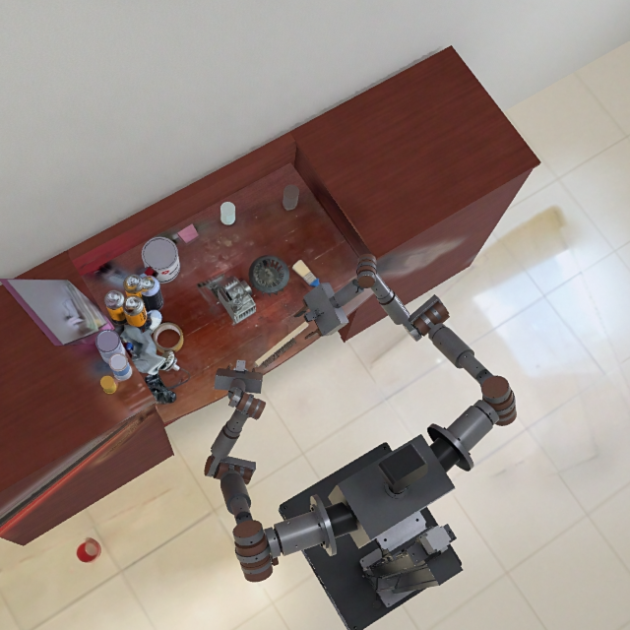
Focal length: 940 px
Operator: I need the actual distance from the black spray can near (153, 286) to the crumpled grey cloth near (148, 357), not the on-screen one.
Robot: 0.23 meters.
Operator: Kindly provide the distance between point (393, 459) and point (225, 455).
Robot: 0.63 meters.
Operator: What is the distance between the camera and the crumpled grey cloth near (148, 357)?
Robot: 2.98 meters.
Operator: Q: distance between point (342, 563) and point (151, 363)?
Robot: 1.03 meters.
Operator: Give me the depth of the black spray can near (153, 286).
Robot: 2.94 meters.
